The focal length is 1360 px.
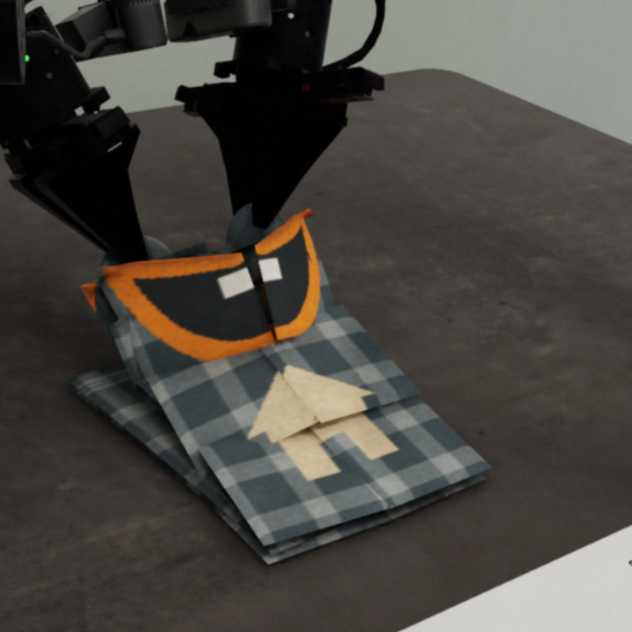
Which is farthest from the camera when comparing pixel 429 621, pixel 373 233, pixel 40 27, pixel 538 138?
pixel 538 138

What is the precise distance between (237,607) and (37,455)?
6.86 inches

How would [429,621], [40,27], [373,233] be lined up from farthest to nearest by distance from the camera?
[373,233] → [40,27] → [429,621]

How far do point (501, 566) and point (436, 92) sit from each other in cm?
81.8

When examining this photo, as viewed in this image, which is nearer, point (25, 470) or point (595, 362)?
point (25, 470)

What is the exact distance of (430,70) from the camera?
1.507 m

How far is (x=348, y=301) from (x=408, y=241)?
0.409ft

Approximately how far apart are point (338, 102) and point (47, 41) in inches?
7.01

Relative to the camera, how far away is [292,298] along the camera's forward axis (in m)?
0.806

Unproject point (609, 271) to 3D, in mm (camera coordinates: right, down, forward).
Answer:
(227, -35, 1049)

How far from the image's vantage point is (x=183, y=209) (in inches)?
43.72

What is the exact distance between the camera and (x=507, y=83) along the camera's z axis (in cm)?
160.6

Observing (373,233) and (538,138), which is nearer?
(373,233)

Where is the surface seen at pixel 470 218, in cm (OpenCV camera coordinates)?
(12.9, -8.1, 112.8)

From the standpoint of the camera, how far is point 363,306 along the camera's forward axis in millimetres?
970

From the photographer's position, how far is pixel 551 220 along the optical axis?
113.4cm

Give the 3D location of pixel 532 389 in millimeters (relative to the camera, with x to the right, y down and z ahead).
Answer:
(140, 48, 876)

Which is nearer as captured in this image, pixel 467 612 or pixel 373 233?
pixel 467 612

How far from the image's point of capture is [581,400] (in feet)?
2.846

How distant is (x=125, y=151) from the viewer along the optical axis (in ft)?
2.490

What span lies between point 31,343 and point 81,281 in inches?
3.91

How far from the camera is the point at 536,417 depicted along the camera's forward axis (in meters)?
0.845

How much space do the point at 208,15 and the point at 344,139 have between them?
503 mm
